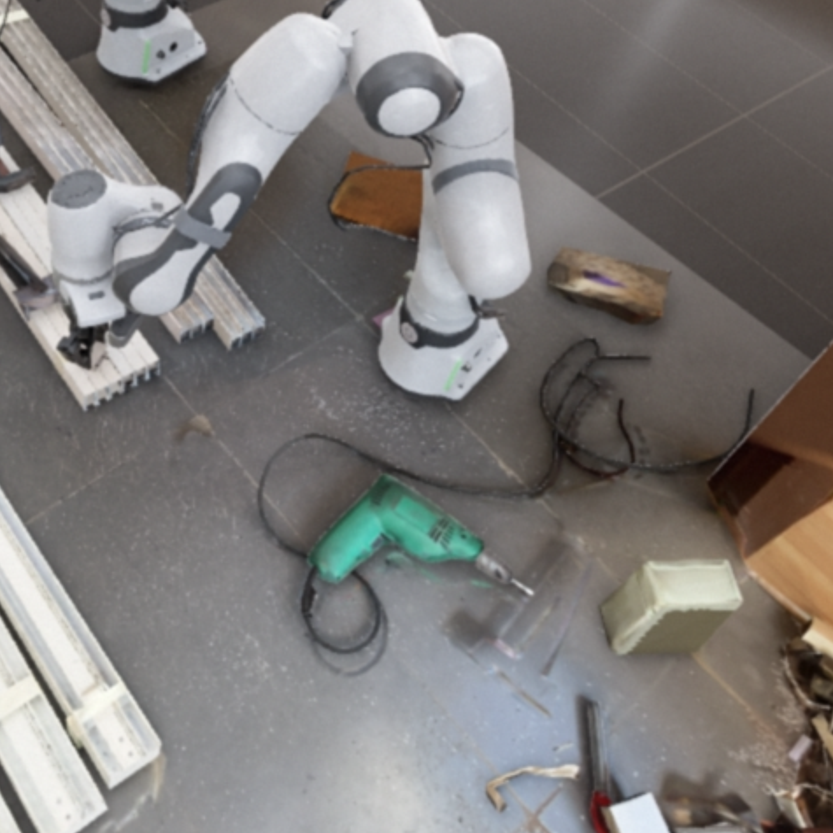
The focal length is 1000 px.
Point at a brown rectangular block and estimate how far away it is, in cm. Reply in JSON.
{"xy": [577, 276], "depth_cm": 179.2}
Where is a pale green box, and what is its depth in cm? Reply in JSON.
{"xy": [698, 600], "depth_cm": 128.0}
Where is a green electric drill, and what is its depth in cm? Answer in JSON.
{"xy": [391, 500], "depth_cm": 142.4}
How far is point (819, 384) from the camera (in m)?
1.311
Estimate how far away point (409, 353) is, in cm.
155.5
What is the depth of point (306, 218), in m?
1.850
